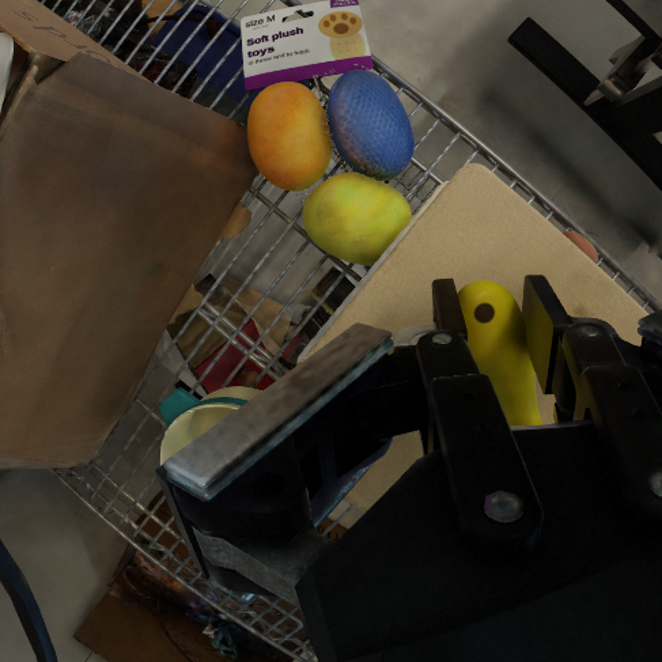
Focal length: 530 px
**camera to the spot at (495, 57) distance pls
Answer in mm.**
1006 millimeters

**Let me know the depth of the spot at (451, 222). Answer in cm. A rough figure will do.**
20 centimeters

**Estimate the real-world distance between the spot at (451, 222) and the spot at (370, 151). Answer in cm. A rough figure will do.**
17 centimeters

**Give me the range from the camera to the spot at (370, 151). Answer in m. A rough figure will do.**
0.36 meters

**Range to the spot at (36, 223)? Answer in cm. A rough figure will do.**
30 centimeters

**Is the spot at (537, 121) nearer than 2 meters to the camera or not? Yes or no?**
yes

